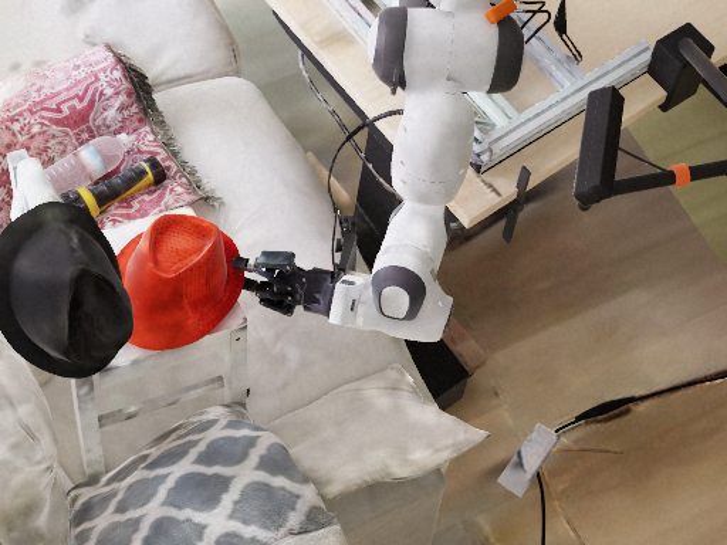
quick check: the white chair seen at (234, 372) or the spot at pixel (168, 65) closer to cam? The white chair seen at (234, 372) is closest.
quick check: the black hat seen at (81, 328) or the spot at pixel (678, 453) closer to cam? The black hat seen at (81, 328) is closest.
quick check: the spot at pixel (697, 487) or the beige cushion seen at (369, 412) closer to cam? The beige cushion seen at (369, 412) is closest.
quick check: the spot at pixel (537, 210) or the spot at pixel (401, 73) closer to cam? The spot at pixel (401, 73) is closest.
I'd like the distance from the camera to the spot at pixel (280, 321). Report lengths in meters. I'd say 2.70 m.
